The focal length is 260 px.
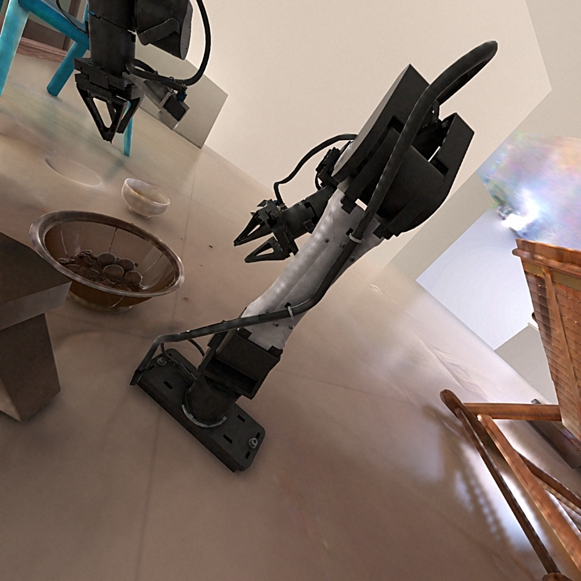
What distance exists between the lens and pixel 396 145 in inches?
7.54

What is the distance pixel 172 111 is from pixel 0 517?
0.539 meters

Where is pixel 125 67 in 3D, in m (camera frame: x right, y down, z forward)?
(-0.253, -0.340, 0.392)

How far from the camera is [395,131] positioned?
8.60 inches

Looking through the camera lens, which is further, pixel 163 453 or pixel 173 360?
pixel 173 360

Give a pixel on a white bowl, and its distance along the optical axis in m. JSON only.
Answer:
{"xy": [141, 206], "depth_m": 0.659}

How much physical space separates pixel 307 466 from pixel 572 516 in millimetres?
1192

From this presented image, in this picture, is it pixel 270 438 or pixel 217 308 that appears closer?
pixel 270 438

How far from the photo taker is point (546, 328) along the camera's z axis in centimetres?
78.6

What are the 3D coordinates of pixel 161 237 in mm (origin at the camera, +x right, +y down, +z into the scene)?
(-345, -142, 689)

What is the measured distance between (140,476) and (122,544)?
5.5 centimetres

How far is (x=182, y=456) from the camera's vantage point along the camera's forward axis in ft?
1.055

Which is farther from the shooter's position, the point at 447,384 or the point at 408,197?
the point at 447,384

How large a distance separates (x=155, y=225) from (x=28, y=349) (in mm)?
585

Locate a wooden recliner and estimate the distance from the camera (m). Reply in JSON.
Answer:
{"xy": [550, 312], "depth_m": 0.738}

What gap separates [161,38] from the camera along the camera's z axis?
1.175ft

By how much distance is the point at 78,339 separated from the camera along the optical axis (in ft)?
1.155

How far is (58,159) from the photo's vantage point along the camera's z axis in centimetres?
66.8

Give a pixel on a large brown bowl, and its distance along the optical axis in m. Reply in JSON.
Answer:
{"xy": [128, 244], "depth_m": 0.477}

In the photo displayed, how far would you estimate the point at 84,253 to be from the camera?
43.1 centimetres
